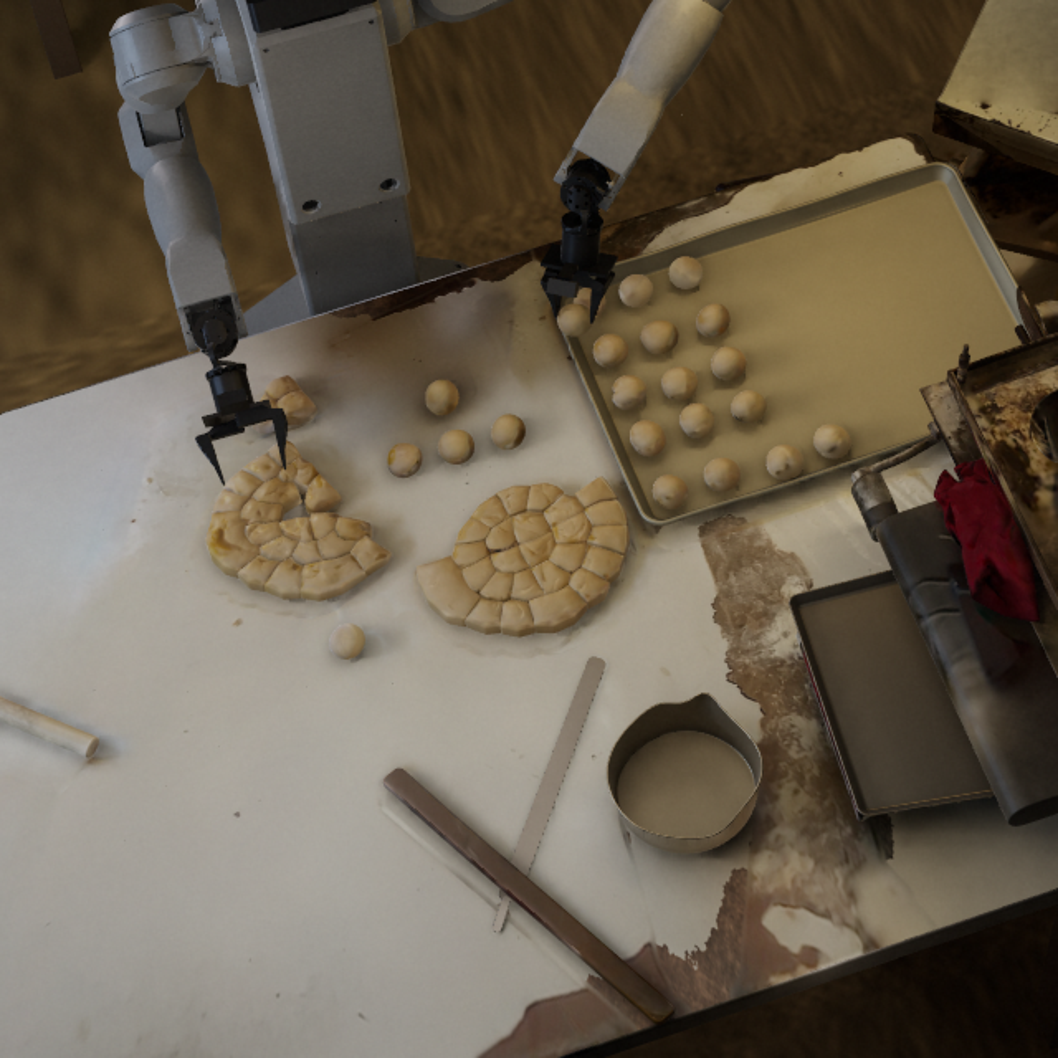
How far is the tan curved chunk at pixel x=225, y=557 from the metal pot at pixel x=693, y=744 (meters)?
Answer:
0.75 m.
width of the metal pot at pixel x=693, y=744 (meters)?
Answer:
0.22 m.
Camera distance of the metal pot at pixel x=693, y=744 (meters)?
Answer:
4.26 m.
